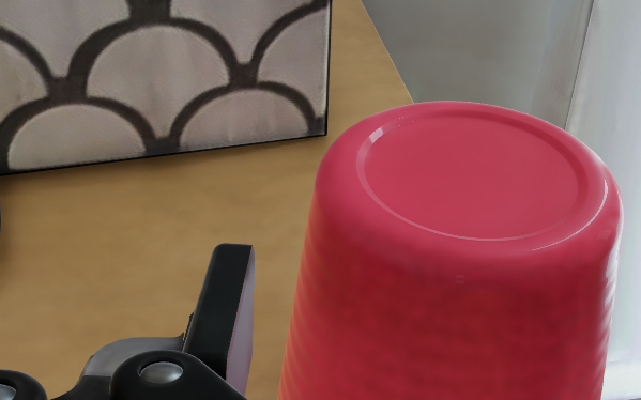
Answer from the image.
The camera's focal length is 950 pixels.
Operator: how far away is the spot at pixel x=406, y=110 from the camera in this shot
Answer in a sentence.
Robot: From where the picture was taken, the spot at pixel x=406, y=110 is about 0.186 m away.
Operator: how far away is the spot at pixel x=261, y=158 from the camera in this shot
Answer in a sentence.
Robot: From where the picture was taken, the spot at pixel x=261, y=158 is about 0.322 m away.
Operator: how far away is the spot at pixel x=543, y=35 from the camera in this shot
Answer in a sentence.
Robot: From where the picture was taken, the spot at pixel x=543, y=35 is about 0.530 m away.
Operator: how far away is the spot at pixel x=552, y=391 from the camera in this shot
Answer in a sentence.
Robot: From where the picture was taken, the spot at pixel x=552, y=391 is about 0.166 m away.
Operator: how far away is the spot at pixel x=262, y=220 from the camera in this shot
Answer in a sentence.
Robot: From where the picture was taken, the spot at pixel x=262, y=220 is about 0.294 m away.
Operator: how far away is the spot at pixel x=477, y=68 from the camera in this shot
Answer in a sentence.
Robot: From where the picture was taken, the spot at pixel x=477, y=68 is about 0.536 m away.
